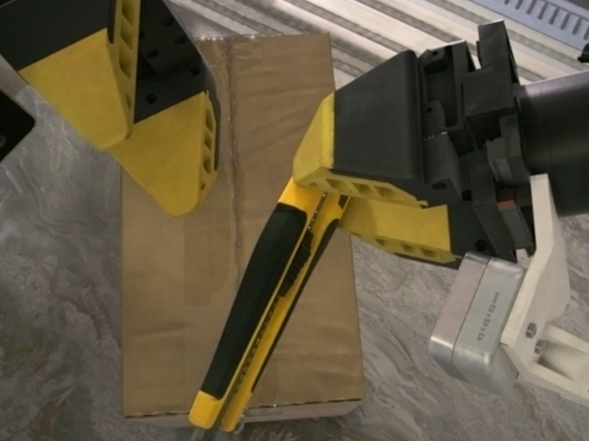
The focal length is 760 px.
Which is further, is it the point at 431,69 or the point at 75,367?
the point at 75,367

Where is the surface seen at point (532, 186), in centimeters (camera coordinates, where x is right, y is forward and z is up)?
(8.8, 27.7, 1.2)

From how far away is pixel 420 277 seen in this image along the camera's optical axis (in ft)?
1.972

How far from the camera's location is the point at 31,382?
1.881 ft

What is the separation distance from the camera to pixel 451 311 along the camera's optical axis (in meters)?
0.266

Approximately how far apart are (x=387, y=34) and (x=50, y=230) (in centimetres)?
33.0

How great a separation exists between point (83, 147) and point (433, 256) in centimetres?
37.5

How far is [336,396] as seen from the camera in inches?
16.22

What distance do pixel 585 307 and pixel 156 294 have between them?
35.2 centimetres

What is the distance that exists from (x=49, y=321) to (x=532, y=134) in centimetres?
42.5

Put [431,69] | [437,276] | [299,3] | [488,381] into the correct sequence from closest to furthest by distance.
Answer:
[488,381] → [431,69] → [437,276] → [299,3]

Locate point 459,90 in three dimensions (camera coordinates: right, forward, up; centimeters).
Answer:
(6.3, 28.8, 5.0)

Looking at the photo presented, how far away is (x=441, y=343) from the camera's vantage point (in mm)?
263

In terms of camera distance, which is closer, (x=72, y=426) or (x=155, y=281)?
(x=155, y=281)

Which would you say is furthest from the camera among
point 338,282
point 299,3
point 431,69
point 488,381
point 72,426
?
point 299,3

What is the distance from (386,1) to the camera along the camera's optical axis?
67.4 centimetres

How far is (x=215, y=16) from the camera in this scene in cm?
68.6

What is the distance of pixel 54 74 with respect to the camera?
0.272 meters

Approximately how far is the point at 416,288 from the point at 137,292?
252 mm

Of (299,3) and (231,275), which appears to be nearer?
(231,275)

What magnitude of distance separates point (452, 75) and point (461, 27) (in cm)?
39.2

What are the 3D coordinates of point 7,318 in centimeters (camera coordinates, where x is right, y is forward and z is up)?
(-22.1, 58.7, -7.5)

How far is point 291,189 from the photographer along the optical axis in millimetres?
330
